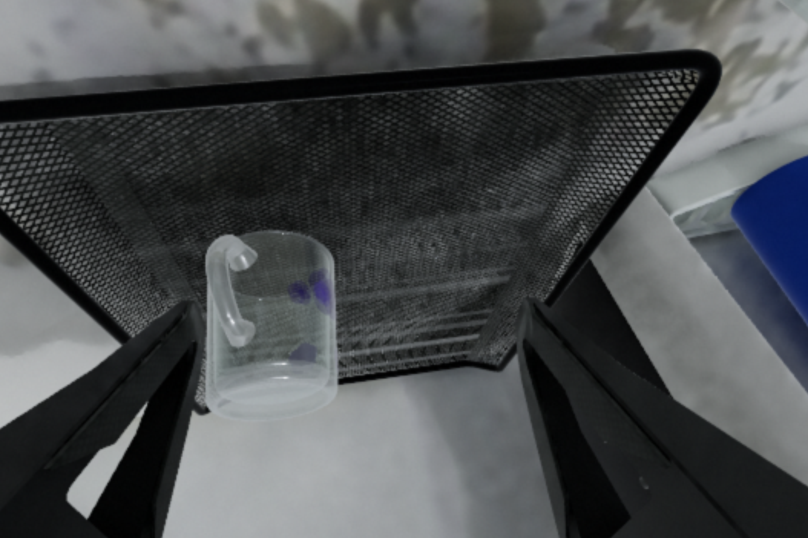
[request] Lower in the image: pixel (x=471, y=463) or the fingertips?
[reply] Pixel (x=471, y=463).
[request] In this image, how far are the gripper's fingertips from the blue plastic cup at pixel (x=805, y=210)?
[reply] 22.2 cm.
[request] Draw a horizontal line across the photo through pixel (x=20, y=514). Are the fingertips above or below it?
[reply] Above.
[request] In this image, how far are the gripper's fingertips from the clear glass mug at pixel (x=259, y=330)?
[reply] 8.0 cm.
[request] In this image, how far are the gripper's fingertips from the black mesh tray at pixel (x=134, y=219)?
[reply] 13.9 cm.
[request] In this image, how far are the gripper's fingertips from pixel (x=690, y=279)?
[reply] 18.2 cm.
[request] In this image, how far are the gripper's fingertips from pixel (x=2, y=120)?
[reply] 11.9 cm.
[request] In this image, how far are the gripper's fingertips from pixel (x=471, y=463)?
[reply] 34.5 cm.
